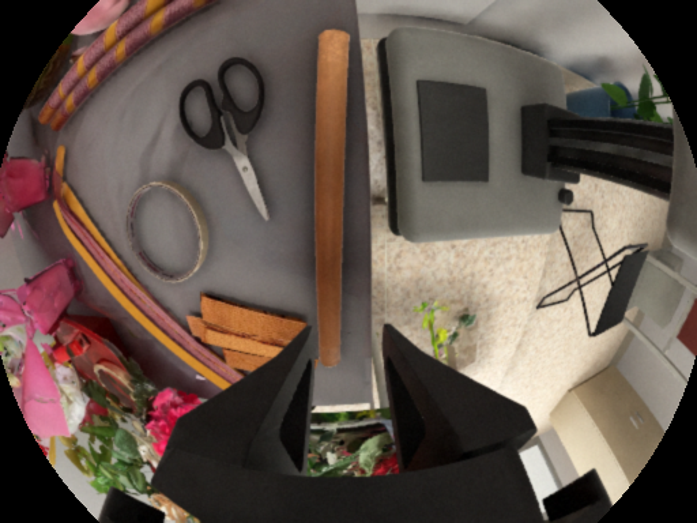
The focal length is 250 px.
Query: closer to camera: the yellow ribbon strip near column 85, row 254 or the spot at pixel column 519, row 96?
Result: The yellow ribbon strip near column 85, row 254, by the look of it.
Query: Can you tell how far the black stool near column 625, row 278 is from the camera?
Result: Estimated at 43.5 centimeters.
Query: Please tell me whether the pink wrapped bouquet near column 72, row 290 or the black scissors near column 248, row 120 is farther from the camera.
Result: Farther: the pink wrapped bouquet
Query: Between the spot at pixel column 410, row 352 and the brown stick near column 330, row 305, which is at greater depth?
Result: The more distant is the brown stick near column 330, row 305.
Query: What's the camera's distance to the spot at pixel column 474, row 66?
Result: Maybe 33.8 centimeters.
Query: Give the depth of the orange-brown flat scrap near column 274, row 327 relative to the camera.
Result: Maybe 18.9 centimeters.
